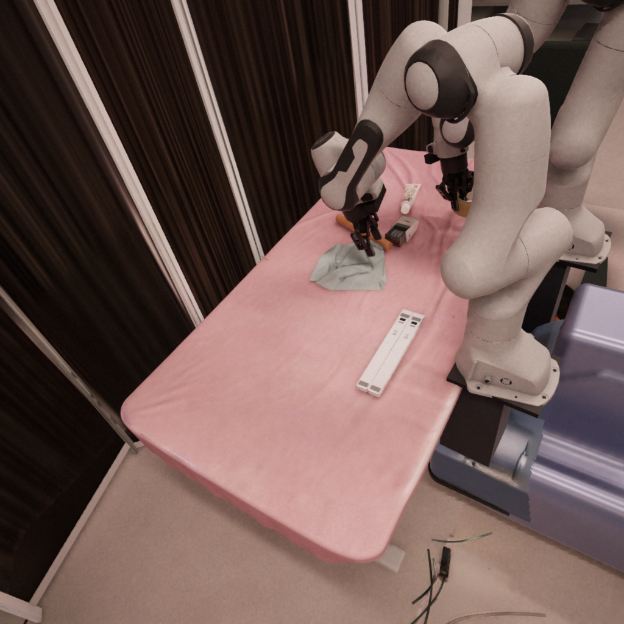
[request] Which object lies further away from the lens, the cloth at 344,260 or the long flat white slab at 405,323?
(1) the long flat white slab
(2) the cloth
[reply] (2) the cloth
[request] how far away is the point at 368,78 from the camera in this shot
(1) 4 ft
(2) 6 ft
(3) 11 ft
(4) 2 ft
[reply] (2) 6 ft
[request] How far apart are the cloth at 344,260 and the long flat white slab at 405,323 in real space, point to point? Roughly is fine.
[reply] 1 ft
